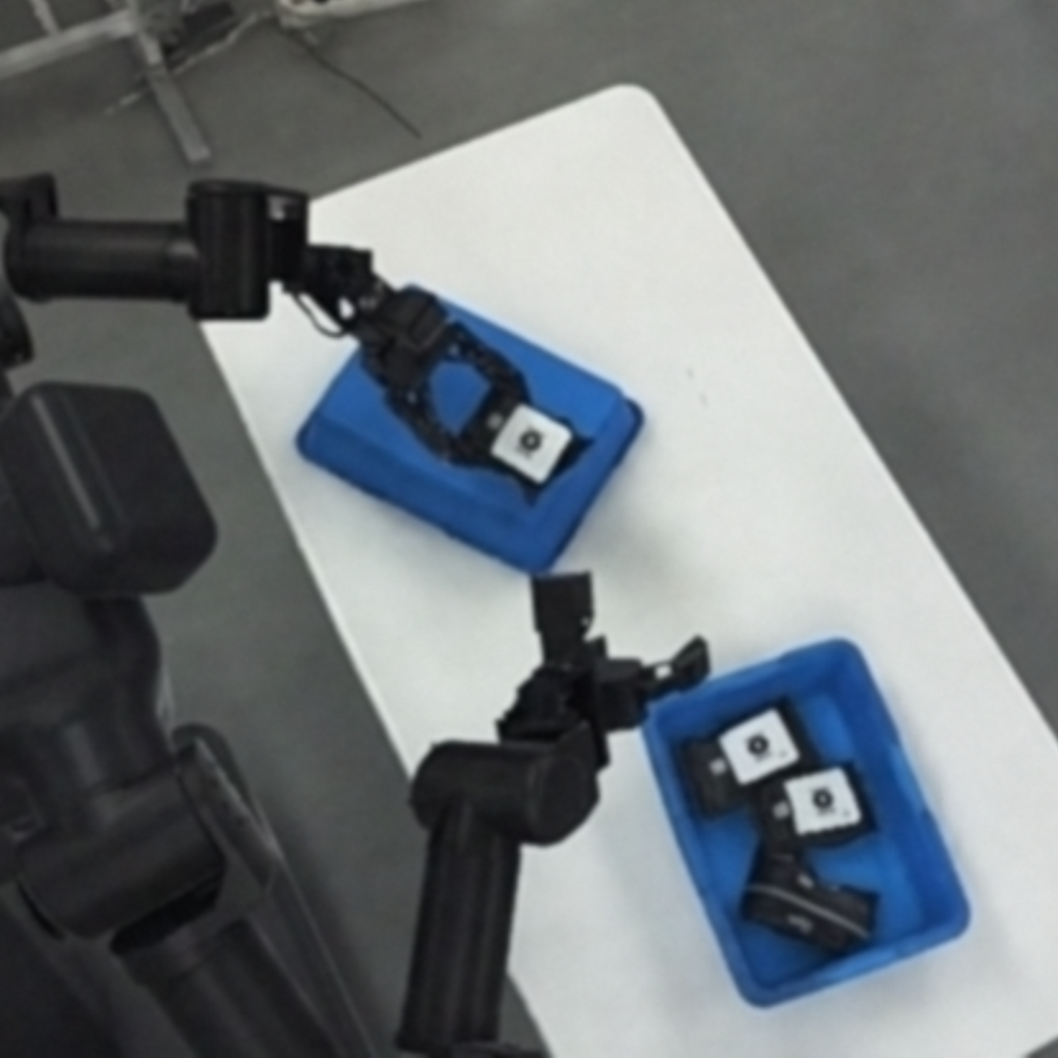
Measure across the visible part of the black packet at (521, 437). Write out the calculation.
True size: about 7.7 cm
Endpoints: (493, 470), (544, 411)
Size in the image = sqrt((544 - 493)^2 + (470 - 411)^2) = 78 px
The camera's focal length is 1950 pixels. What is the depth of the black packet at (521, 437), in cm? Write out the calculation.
Depth = focal length * true size / size in the image = 1950 * 7.7 / 78 = 192.5 cm
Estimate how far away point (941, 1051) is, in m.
1.88
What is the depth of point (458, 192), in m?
2.27
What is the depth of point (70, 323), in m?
3.00
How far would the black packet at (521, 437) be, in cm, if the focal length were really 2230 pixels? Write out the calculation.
Depth = focal length * true size / size in the image = 2230 * 7.7 / 78 = 220.1 cm
